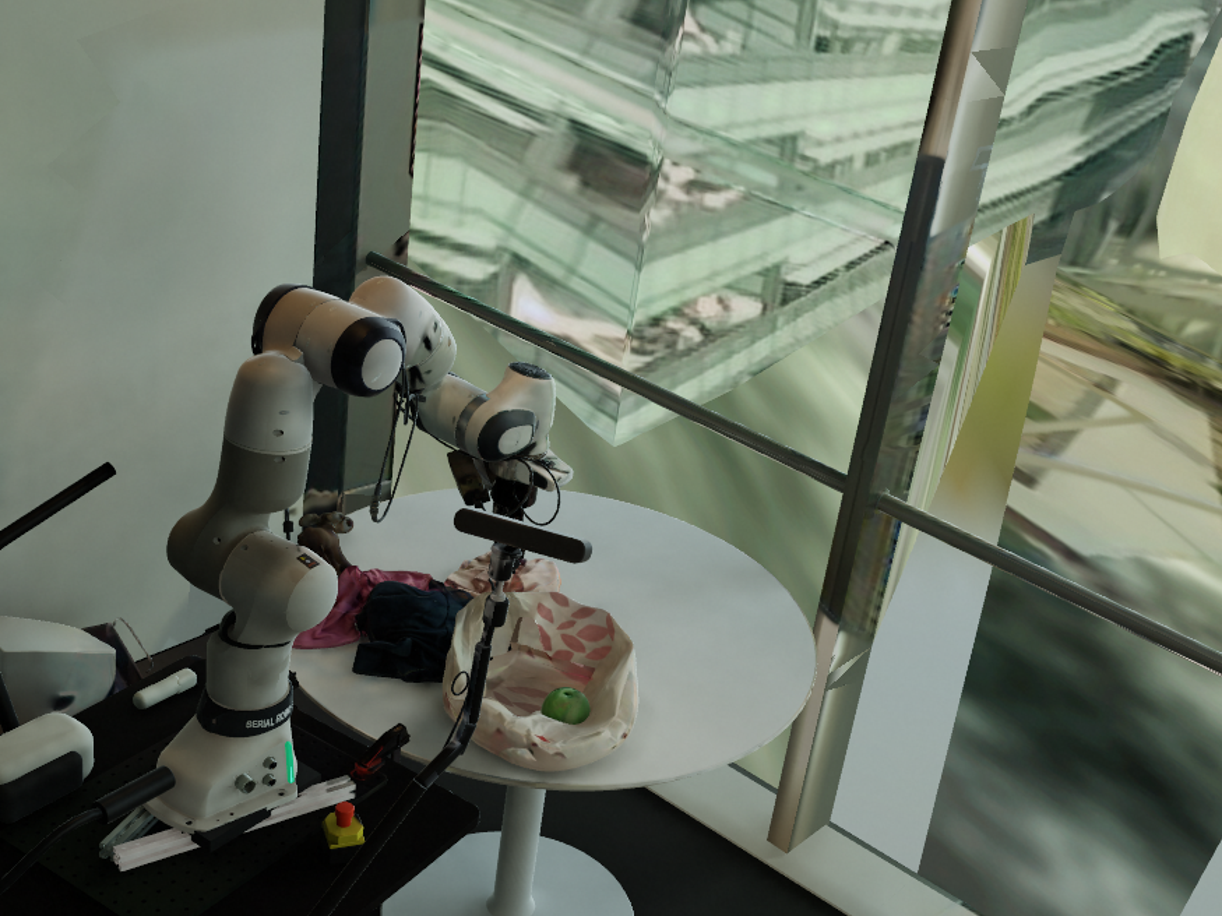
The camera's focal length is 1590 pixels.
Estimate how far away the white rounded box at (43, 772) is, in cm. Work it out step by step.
True size: about 12.0 cm
Edge pixels: (19, 726), (57, 798)
Size in the image = sqrt((57 - 19)^2 + (798 - 726)^2) = 81 px
Distance from the camera = focal length * true size / size in the image = 1590 * 12.0 / 81 = 235.6 cm
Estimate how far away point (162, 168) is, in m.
3.336
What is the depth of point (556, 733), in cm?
250.9
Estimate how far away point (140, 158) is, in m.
3.284
